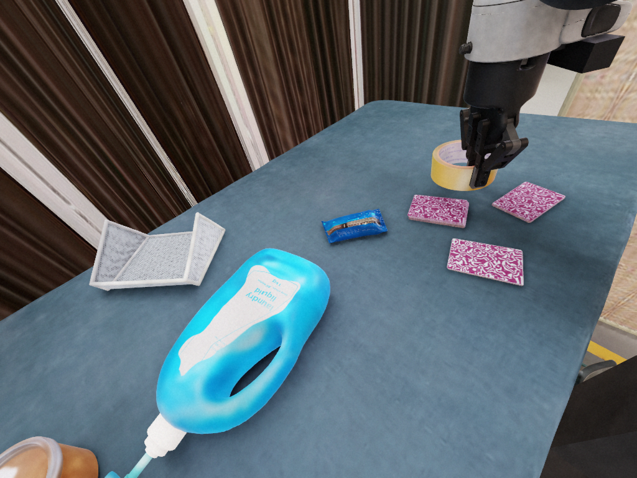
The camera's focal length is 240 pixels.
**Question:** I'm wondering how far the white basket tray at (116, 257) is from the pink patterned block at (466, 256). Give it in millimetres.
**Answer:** approximately 644 mm

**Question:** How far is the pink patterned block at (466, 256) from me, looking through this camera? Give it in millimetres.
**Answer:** approximately 363 mm

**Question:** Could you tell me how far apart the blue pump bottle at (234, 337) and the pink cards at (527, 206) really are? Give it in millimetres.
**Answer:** approximately 484 mm

